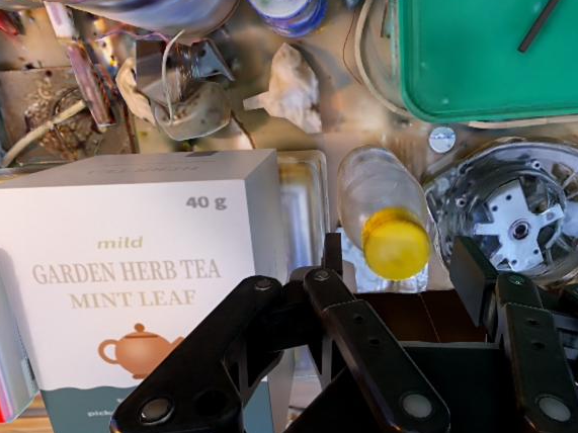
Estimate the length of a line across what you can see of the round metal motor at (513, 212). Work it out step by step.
Real size ≈ 9.0 cm
Edges: (462, 181), (556, 238)
Size in the image = √((556 - 462)² + (238 - 181)²) = 110 px
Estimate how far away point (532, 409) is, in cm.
6.6
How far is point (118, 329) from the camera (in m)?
0.159
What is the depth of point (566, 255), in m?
0.313
